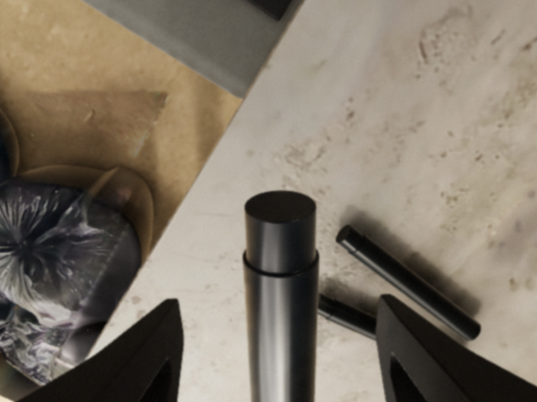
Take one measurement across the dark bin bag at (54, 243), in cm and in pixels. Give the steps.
Physical span ≈ 34.2 cm
Opposite edges: (11, 300), (110, 170)
Span in the image = √((110 − 11)² + (300 − 170)²) = 163 px
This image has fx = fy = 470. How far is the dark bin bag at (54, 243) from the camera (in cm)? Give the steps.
Distance = focal length × physical span ÷ span in the image = 470 × 34.2 ÷ 163 = 98.6 cm
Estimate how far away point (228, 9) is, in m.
0.678
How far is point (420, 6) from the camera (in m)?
0.267
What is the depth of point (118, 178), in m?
0.935
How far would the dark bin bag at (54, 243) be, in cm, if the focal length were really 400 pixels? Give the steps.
Distance = focal length × physical span ÷ span in the image = 400 × 34.2 ÷ 163 = 83.9 cm
